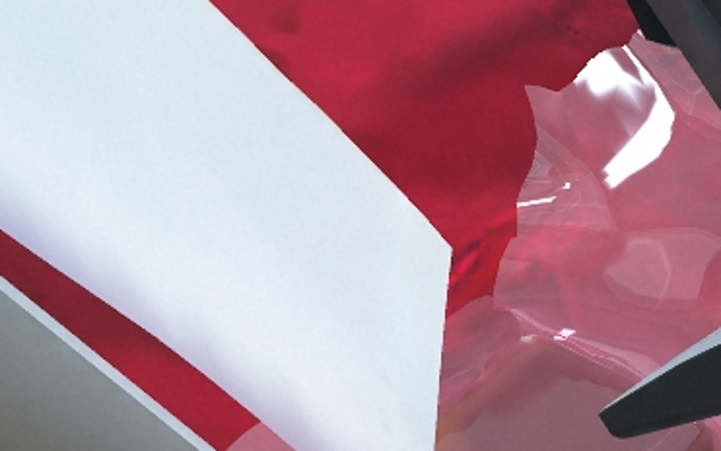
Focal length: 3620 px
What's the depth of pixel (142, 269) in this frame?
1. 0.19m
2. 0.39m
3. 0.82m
2

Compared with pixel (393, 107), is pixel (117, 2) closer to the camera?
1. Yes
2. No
1

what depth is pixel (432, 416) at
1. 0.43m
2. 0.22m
1

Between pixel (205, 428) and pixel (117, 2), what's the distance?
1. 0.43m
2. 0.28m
2

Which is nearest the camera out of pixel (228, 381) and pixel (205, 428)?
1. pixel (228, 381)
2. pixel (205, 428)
1

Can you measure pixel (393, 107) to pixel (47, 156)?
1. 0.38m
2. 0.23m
1

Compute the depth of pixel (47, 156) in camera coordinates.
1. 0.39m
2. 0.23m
1

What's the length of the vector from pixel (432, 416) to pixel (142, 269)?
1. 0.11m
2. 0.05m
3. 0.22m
2

